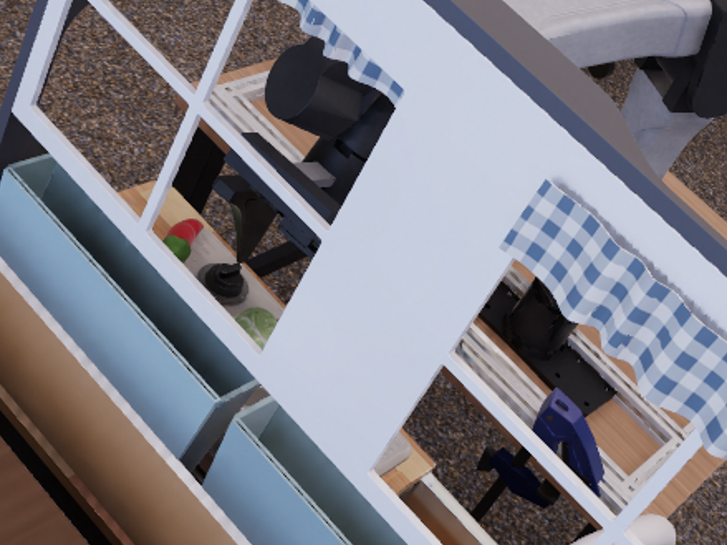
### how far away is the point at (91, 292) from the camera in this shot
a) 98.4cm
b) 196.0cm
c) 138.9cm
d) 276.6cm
a

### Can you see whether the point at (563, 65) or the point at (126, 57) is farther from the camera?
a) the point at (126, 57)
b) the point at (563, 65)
a

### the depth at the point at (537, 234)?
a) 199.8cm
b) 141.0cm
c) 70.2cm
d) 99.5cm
c

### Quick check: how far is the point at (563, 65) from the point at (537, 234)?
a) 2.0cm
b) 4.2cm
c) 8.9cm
c

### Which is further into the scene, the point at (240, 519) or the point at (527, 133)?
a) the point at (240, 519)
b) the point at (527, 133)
a

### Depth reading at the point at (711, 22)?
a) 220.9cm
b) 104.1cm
b

